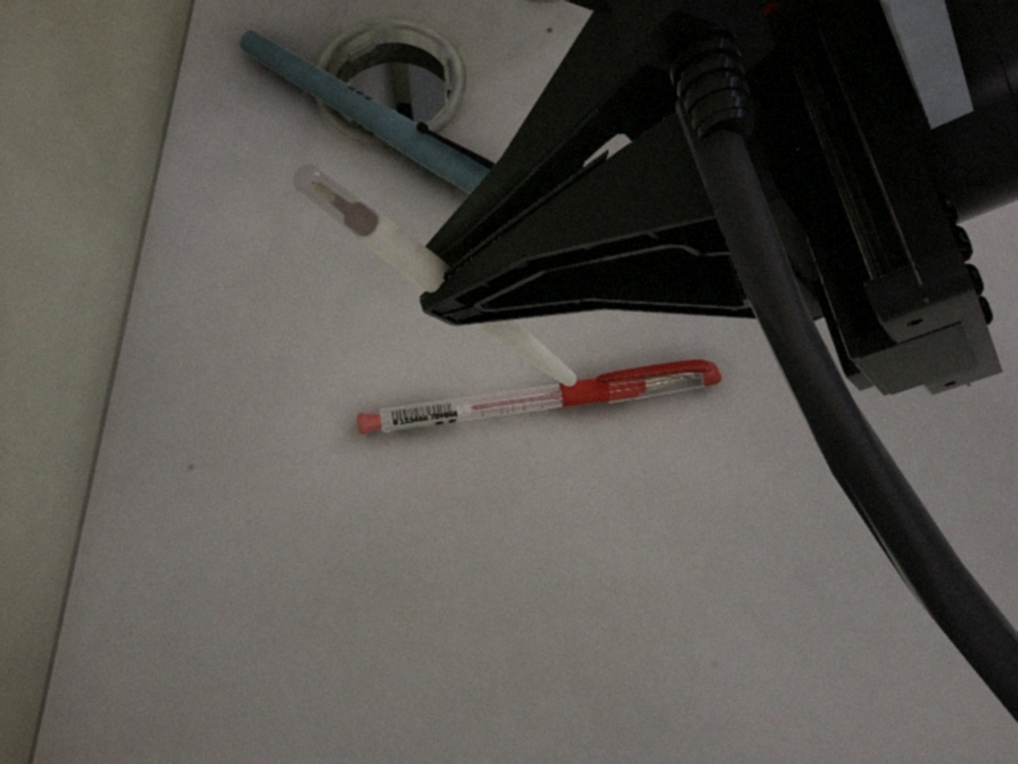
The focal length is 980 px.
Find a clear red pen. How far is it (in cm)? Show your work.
Location: (451, 407)
Edges: (358, 423), (609, 388)
Size in pixels = sqrt((609 - 358)^2 + (423 - 388)^2) = 253 px
Real size: about 10.1 cm
Depth = focal length * real size / size in pixels = 980 * 10.1 / 253 = 39.1 cm
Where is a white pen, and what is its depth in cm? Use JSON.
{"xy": [426, 277], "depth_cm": 20.4}
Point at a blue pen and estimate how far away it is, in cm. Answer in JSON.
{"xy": [269, 49], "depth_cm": 44.0}
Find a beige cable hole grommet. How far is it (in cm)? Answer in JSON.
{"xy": [358, 41], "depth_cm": 46.0}
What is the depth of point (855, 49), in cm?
14.8
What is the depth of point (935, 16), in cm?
12.4
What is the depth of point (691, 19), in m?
0.104
